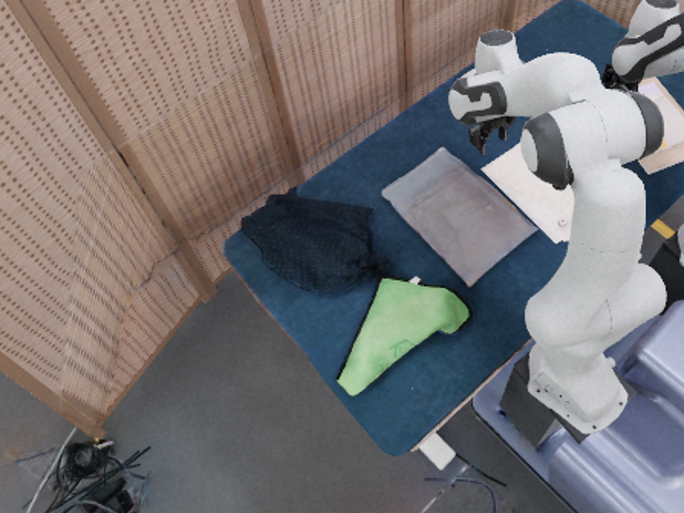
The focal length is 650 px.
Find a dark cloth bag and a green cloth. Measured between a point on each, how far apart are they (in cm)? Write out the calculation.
Dark cloth bag: at (312, 258), depth ≈ 158.8 cm
Green cloth: at (374, 351), depth ≈ 146.9 cm
Gap across the image ≈ 25.4 cm
Depth gap = 158.8 − 146.9 = 11.9 cm
Total distance = √(gap across the image² + depth gap²) = √(25.4² + 11.9²) = 28.0 cm
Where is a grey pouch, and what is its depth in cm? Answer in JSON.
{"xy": [436, 202], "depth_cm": 166.8}
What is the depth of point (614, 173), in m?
0.96
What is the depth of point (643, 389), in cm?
151.2
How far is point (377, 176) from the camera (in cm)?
174.0
